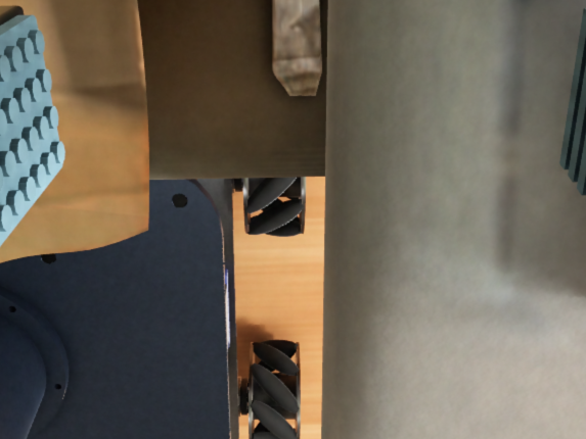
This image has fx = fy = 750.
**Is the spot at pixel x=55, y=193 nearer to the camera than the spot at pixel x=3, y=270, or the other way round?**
spot at pixel x=55, y=193

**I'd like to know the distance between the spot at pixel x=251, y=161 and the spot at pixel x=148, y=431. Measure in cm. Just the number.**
39.2

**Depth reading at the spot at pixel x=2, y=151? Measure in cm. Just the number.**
9.1

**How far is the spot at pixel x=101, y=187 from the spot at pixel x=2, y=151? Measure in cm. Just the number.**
23.8

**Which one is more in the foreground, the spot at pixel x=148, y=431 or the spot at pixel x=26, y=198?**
spot at pixel x=26, y=198

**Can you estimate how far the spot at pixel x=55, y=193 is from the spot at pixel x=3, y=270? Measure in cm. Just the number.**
35.4

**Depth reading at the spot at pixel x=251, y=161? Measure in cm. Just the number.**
43.7

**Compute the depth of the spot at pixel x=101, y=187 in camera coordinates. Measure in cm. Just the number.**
32.4

